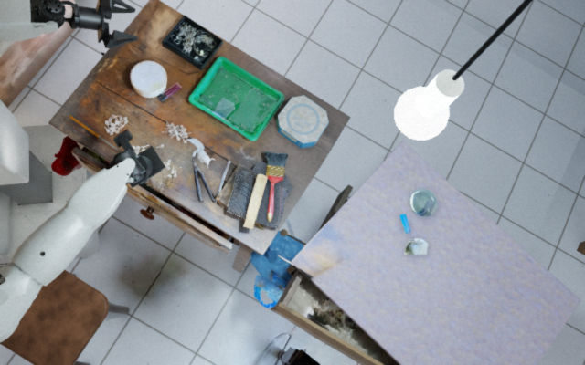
true width of the black box at (201, 46): 0.15 m
the green plastic container at (229, 67) real width: 0.24 m
depth of the red handled paintbrush at (273, 165): 1.60 m
